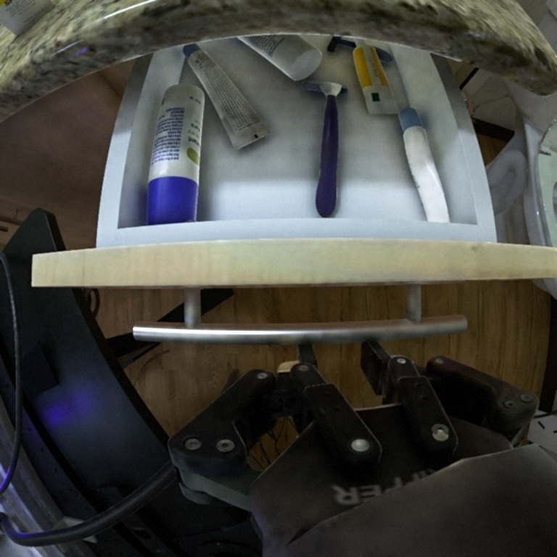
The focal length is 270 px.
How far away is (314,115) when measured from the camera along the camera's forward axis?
195 millimetres

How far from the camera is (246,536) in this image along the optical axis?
0.543ft

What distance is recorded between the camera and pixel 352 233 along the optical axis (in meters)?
0.134

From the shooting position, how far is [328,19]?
3.40 inches

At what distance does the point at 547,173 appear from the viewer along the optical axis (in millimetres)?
461

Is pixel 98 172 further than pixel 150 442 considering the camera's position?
Yes

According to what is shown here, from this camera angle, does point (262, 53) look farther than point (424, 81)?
Yes

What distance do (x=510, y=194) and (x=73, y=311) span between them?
1126 millimetres

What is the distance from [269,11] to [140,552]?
449 mm

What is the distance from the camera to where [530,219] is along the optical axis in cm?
51.4

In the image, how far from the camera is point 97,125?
190 mm

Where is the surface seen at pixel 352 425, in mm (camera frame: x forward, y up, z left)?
(69, -42, -21)

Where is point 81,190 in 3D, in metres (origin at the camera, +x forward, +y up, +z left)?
(0.330, 0.136, 0.305)

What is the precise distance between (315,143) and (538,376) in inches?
59.90

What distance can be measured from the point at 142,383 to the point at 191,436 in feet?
3.330

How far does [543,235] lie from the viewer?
1.578ft

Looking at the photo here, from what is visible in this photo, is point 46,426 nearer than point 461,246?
No

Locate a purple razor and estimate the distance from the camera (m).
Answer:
[331, 138], 0.171 m
